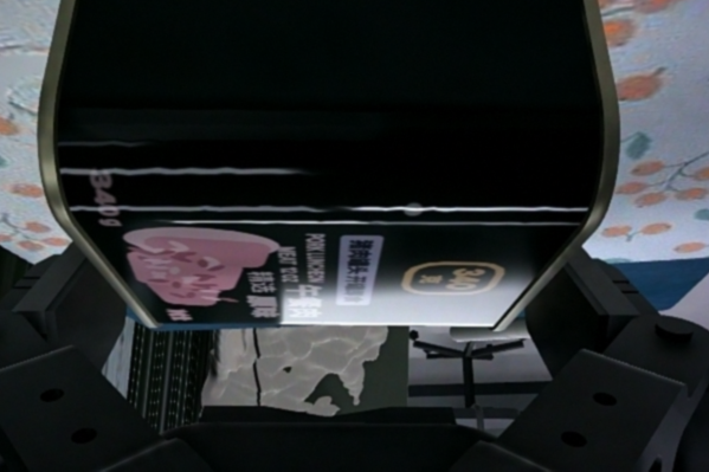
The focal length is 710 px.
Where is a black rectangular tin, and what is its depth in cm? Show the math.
Position in the image: (313, 68)
Opposite edges: (36, 124), (620, 130)
Apparent size = √((620 − 36)² + (130 − 124)²) = 584 px
True size ≈ 8.4 cm
Distance = focal length × true size / apparent size = 710 × 8.4 / 584 = 10.2 cm
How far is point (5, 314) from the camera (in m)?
0.11
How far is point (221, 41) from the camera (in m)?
0.11
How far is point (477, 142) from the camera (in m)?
0.10
